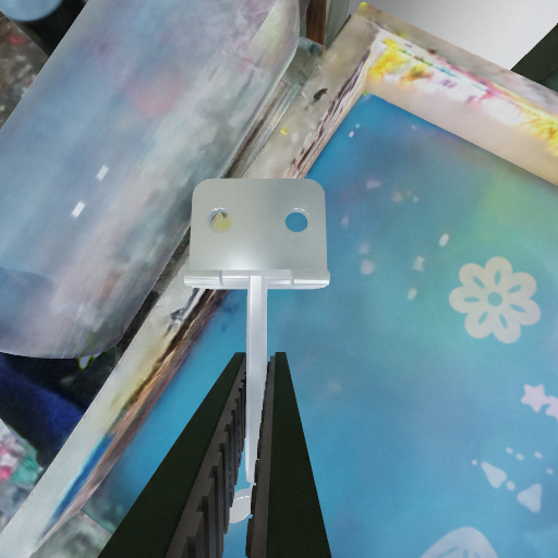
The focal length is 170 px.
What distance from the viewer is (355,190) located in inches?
6.39

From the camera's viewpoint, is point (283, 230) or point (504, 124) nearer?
point (283, 230)

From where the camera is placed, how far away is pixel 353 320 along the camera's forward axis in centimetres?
15.4

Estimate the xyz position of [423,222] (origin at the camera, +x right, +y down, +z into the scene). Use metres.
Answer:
(0.137, -0.053, 0.157)

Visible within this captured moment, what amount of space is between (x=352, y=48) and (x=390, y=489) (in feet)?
1.233

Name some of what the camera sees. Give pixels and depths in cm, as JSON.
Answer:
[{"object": "silver hinge clamp", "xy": [252, 240], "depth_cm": 6.7}]

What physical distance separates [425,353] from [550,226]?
0.164 m

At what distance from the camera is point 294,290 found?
15.8 centimetres

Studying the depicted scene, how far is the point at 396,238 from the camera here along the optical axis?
15.7cm

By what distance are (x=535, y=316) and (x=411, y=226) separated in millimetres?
132

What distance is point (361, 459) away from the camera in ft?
0.477

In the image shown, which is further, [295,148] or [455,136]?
[455,136]

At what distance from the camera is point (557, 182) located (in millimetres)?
153

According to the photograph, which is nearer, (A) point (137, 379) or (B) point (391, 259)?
(A) point (137, 379)

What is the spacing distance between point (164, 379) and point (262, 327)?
15.1cm

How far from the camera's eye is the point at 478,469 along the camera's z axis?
0.141 meters

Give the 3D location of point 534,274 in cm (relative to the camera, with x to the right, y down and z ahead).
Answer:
(23.0, -0.4, 15.0)

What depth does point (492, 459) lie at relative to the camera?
0.141 m
